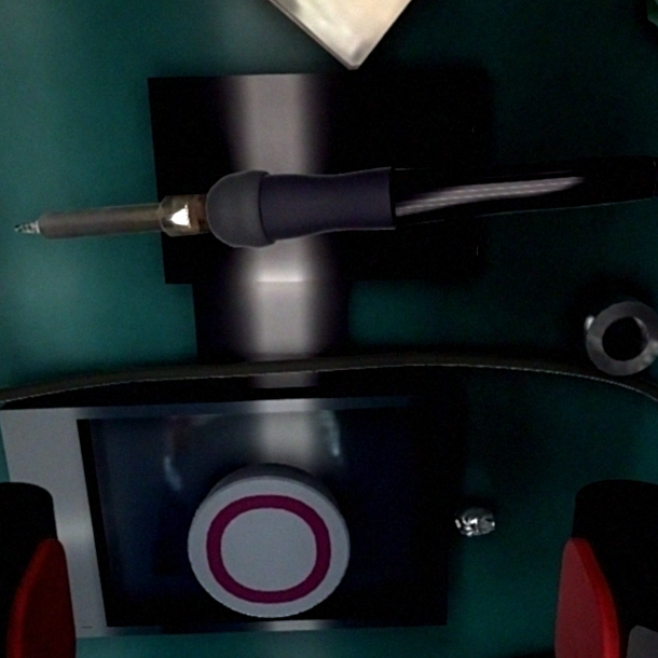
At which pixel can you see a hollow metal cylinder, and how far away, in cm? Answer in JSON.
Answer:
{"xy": [630, 329], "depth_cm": 28.0}

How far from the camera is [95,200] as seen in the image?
267 millimetres

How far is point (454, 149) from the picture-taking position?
18.8 cm

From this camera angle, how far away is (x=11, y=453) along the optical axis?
27.8 centimetres

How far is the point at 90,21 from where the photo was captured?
249mm

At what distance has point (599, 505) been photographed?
0.463ft

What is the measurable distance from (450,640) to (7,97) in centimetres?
29.4

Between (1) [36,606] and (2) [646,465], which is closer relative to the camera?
(1) [36,606]

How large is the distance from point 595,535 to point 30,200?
22.9 centimetres

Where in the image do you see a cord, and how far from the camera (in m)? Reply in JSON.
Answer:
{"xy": [327, 366], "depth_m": 0.275}

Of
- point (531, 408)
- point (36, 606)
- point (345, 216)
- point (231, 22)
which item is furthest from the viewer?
point (531, 408)

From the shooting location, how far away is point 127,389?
0.948 ft

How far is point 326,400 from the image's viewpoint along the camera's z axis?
0.273 m

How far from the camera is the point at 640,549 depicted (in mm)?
127

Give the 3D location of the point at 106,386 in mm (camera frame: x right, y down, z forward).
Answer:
(-91, 24, 288)

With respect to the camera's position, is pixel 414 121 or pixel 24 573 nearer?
pixel 24 573

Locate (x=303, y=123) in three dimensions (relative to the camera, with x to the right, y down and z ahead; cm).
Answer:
(-0.9, -7.4, 25.4)

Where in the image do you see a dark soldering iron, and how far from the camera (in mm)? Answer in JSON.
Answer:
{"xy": [380, 203], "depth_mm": 189}

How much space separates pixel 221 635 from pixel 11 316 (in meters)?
0.170

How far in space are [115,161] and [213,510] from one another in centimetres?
14.0
